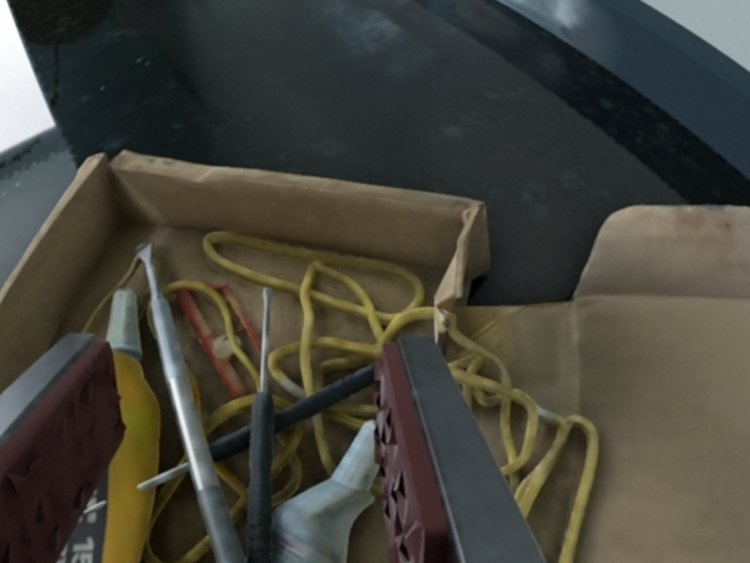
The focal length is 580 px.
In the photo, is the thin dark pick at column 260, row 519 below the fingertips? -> yes
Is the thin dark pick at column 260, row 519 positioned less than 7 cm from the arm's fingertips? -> yes
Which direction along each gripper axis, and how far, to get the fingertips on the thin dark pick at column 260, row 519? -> left: 0.2 cm / down: 4.0 cm / forward: 1.9 cm
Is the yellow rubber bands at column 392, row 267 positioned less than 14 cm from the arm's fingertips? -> yes
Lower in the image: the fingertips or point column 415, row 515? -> point column 415, row 515
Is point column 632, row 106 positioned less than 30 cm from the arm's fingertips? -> yes
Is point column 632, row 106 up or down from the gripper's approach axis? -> up
